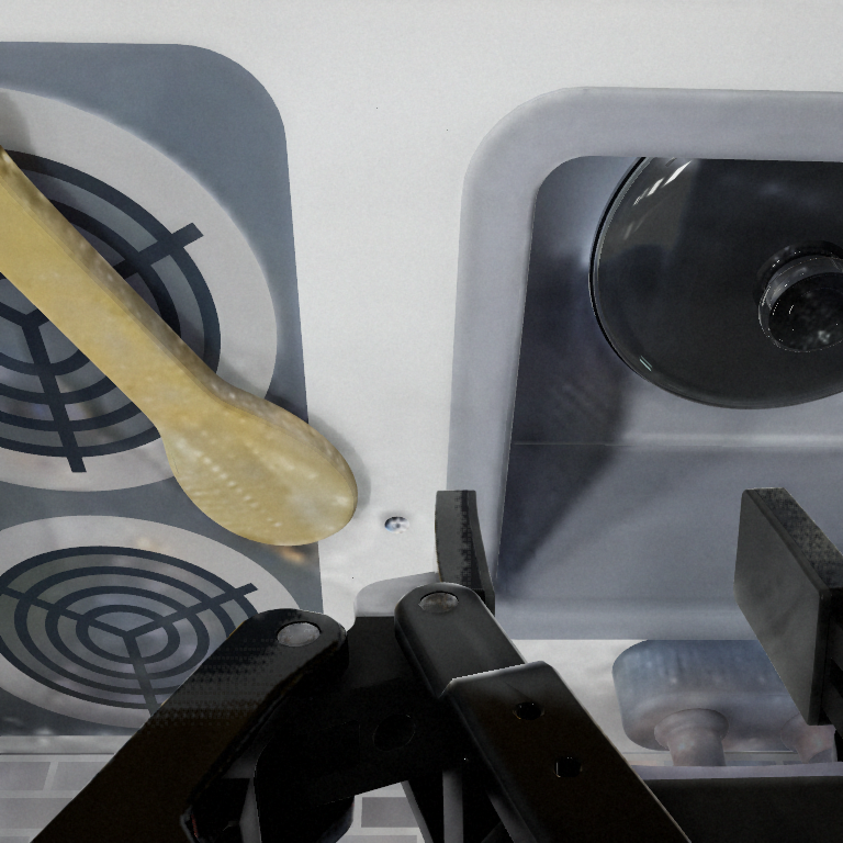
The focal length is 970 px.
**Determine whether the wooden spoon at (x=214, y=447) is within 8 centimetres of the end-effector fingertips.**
no

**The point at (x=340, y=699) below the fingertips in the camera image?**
yes

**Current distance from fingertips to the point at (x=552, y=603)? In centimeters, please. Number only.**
14.7

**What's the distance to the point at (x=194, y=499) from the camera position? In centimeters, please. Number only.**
26.3

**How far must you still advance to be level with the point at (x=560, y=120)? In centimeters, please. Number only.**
5.2

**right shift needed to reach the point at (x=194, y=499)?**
no

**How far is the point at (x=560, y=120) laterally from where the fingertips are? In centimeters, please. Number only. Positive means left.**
0.4

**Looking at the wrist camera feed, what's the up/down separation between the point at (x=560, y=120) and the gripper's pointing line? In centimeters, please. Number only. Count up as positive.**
6.8

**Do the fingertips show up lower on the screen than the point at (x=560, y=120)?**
yes

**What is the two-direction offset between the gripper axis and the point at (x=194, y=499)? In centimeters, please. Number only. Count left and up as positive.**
(9.3, -3.1)

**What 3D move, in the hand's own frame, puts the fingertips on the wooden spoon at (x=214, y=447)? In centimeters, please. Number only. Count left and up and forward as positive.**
(8.5, -1.2, 7.7)

